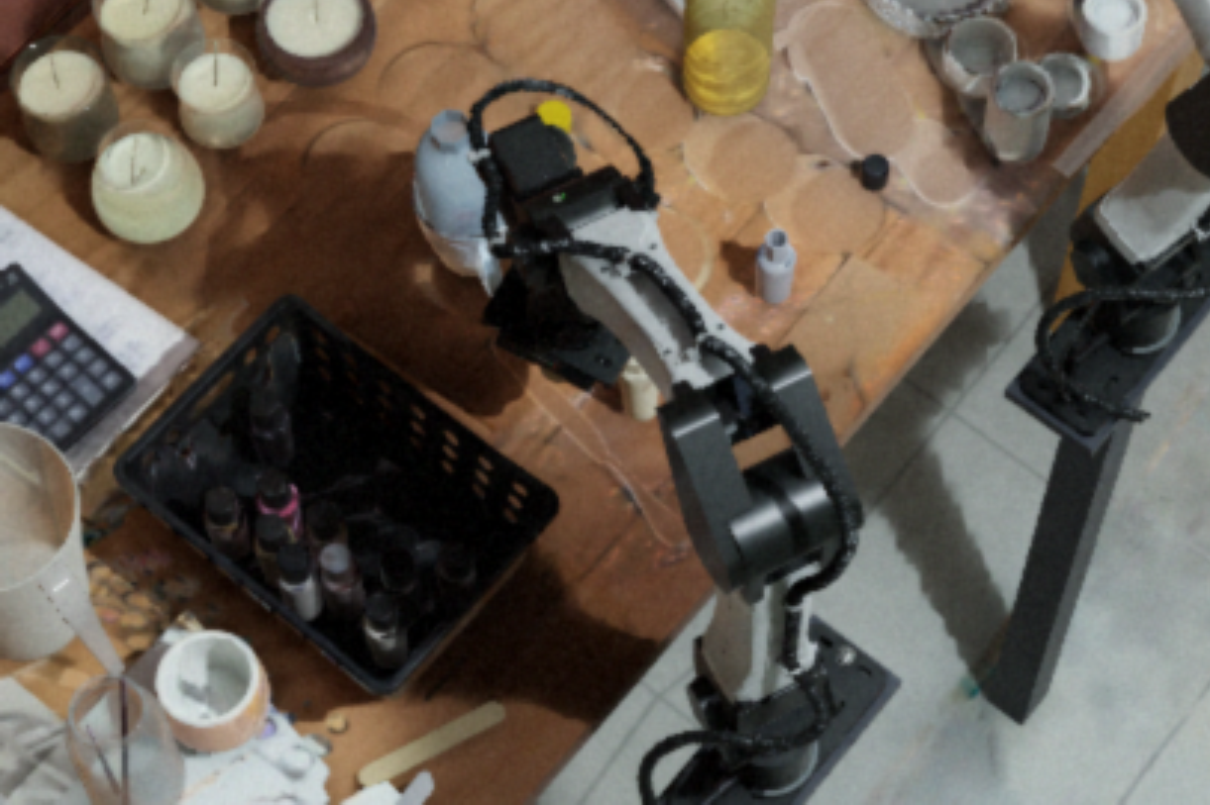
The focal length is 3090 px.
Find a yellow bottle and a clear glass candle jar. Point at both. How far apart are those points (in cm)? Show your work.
Yellow bottle: at (712, 46), depth ≈ 231.7 cm
Clear glass candle jar: at (218, 111), depth ≈ 232.8 cm
Offset across the image ≈ 37.5 cm
Depth offset = 232.8 − 231.7 = 1.1 cm
Distance = √(offset across the image² + depth offset²) = √(37.5² + 1.1²) = 37.5 cm
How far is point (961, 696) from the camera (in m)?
3.05
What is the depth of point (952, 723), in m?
3.04
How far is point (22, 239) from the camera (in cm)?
233.4
